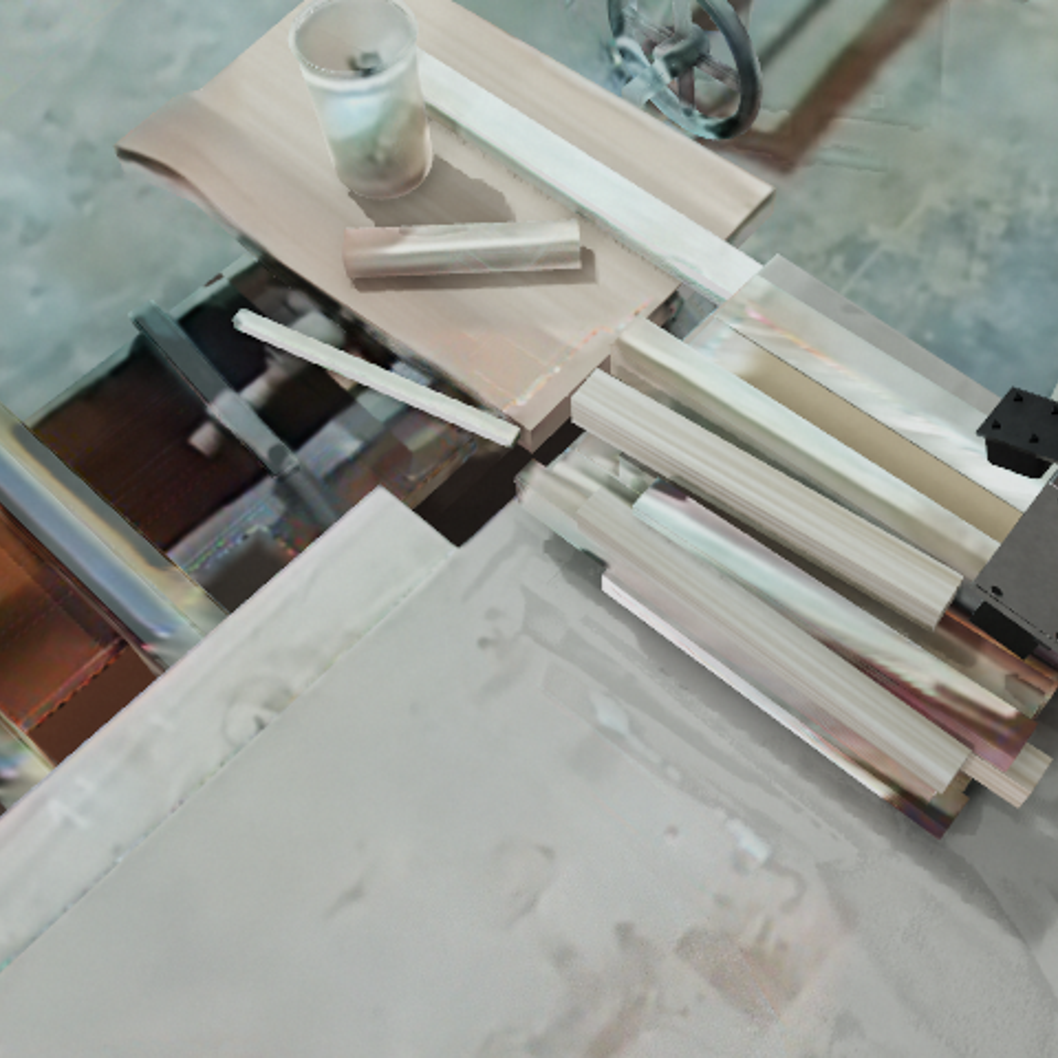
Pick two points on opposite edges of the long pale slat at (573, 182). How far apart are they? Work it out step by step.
Physical span ≈ 5.1 cm
Opposite edges: (561, 202), (590, 156)
Span in pixels = √((590 − 561)² + (202 − 156)²) = 54 px
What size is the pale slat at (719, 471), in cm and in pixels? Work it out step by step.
Physical span ≈ 20.0 cm
Opposite edges: (579, 389), (949, 605)
Span in pixels = √((949 − 579)² + (605 − 389)²) = 428 px
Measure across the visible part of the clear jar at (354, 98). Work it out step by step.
Physical span ≈ 9.7 cm
Opposite edges: (313, 103), (422, 91)
Span in pixels = √((422 − 313)² + (103 − 91)²) = 110 px
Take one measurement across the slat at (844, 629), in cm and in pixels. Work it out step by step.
Physical span ≈ 20.0 cm
Opposite edges: (641, 494), (1022, 748)
Span in pixels = √((1022 − 641)² + (748 − 494)²) = 458 px
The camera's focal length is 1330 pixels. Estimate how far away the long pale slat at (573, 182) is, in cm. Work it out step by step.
Distance from the camera = focal length × physical span ÷ span in pixels = 1330 × 5.1 ÷ 54 = 125.6 cm
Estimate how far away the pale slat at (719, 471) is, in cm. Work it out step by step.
Distance from the camera = focal length × physical span ÷ span in pixels = 1330 × 20.0 ÷ 428 = 62.1 cm
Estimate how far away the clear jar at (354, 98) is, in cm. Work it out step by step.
Distance from the camera = focal length × physical span ÷ span in pixels = 1330 × 9.7 ÷ 110 = 117.3 cm
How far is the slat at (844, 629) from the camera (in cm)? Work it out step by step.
Distance from the camera = focal length × physical span ÷ span in pixels = 1330 × 20.0 ÷ 458 = 58.1 cm
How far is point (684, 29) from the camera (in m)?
1.357
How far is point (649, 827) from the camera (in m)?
0.608
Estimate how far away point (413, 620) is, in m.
0.660
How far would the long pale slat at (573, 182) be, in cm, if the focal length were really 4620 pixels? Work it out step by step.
Distance from the camera = focal length × physical span ÷ span in pixels = 4620 × 5.1 ÷ 54 = 436.3 cm
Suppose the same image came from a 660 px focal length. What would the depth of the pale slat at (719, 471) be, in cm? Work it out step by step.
Distance from the camera = focal length × physical span ÷ span in pixels = 660 × 20.0 ÷ 428 = 30.8 cm
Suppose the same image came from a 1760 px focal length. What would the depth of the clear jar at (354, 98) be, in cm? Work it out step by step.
Distance from the camera = focal length × physical span ÷ span in pixels = 1760 × 9.7 ÷ 110 = 155.2 cm
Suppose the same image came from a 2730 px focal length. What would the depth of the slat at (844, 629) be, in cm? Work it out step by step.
Distance from the camera = focal length × physical span ÷ span in pixels = 2730 × 20.0 ÷ 458 = 119.2 cm
